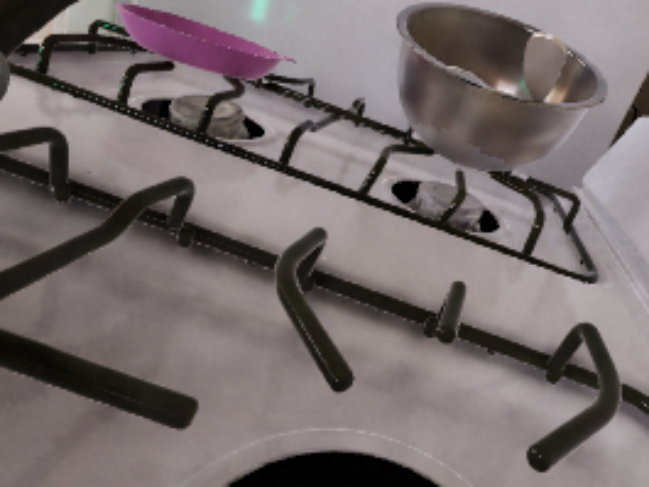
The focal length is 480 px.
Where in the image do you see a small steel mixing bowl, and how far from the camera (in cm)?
(449, 126), 33.2 cm

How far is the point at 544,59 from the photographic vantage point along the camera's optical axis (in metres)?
0.240

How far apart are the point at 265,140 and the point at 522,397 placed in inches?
12.52

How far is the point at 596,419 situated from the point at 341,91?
0.551 metres

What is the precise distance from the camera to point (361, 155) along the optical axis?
48.7 cm

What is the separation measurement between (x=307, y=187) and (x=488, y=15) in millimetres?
258

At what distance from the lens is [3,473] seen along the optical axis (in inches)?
5.69

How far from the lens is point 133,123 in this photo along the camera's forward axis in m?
0.324

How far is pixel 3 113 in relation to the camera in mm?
286

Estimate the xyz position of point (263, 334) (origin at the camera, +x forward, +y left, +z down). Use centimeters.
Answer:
(21.3, 2.4, 3.8)

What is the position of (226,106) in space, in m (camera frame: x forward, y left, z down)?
(0.450, 0.085, -0.126)

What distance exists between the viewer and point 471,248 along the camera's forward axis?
28.4 centimetres

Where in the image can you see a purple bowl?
[194,52]

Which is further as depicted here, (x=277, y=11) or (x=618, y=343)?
(x=277, y=11)

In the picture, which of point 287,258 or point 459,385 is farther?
point 459,385

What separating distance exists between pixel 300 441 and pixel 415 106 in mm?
262

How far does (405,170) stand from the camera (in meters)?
0.483

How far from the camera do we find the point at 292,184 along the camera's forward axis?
0.302 meters

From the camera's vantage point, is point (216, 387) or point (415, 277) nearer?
point (216, 387)
